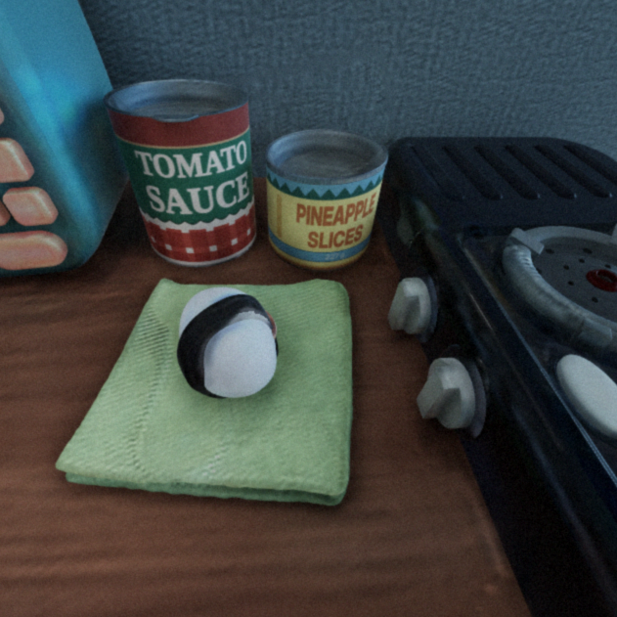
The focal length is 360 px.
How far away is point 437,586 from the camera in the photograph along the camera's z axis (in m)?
0.117

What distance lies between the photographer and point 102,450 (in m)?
0.132

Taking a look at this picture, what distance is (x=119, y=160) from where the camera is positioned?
0.714 ft

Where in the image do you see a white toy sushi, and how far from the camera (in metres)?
[221, 348], 0.130 metres

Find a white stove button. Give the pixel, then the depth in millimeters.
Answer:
[598,411], 113 millimeters

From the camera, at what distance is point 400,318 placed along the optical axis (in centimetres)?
17.7

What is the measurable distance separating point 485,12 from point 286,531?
322mm

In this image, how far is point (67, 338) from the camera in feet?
0.575

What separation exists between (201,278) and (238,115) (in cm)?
8.9

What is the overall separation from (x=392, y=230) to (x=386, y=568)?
0.176 m

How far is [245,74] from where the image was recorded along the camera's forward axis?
0.247 m

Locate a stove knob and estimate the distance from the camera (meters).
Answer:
(408, 307), 0.171 meters

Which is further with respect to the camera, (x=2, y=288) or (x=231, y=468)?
(x=2, y=288)

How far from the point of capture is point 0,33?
12.8 centimetres

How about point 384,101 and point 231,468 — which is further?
point 384,101

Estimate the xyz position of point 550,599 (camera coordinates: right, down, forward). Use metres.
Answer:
(0.070, 0.084, 0.104)

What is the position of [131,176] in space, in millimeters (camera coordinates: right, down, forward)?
(-91, -68, 183)

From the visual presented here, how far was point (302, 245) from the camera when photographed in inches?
8.08

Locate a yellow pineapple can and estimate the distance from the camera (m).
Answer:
(320,202), 0.183 m

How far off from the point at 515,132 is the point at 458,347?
0.254m

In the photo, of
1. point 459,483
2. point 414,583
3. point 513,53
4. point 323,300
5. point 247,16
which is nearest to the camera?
point 414,583

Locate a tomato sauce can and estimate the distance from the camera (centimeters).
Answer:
(169, 143), 16.1 centimeters
